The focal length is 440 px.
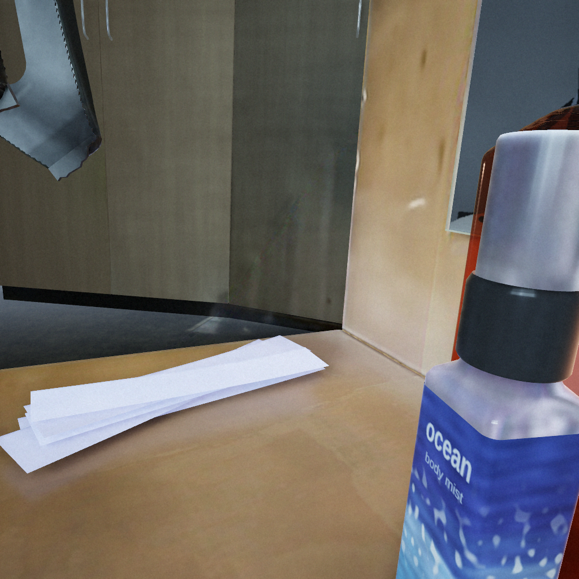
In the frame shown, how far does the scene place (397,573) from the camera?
76 mm

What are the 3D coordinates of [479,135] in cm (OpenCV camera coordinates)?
(6.5, -5.2, 14.9)

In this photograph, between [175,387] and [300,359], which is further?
[300,359]

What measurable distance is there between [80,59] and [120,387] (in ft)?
0.32

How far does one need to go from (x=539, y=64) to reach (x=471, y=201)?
4.4 centimetres

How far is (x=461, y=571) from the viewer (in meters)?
0.06

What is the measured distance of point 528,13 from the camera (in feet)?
0.43

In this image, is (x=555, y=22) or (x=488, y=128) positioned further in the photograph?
(x=488, y=128)

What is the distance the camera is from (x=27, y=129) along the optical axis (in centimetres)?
9.7

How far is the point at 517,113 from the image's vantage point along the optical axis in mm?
136

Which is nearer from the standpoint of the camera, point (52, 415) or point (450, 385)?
point (450, 385)

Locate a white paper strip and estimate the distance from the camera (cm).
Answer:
(63, 402), 13.3 cm

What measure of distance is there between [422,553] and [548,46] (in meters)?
0.14

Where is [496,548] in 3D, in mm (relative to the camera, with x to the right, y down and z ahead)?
(27, 34, 58)

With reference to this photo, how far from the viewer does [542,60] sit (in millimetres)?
128

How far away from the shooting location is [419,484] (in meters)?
0.07

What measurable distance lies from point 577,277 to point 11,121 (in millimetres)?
112

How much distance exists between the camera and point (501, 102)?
0.14 meters
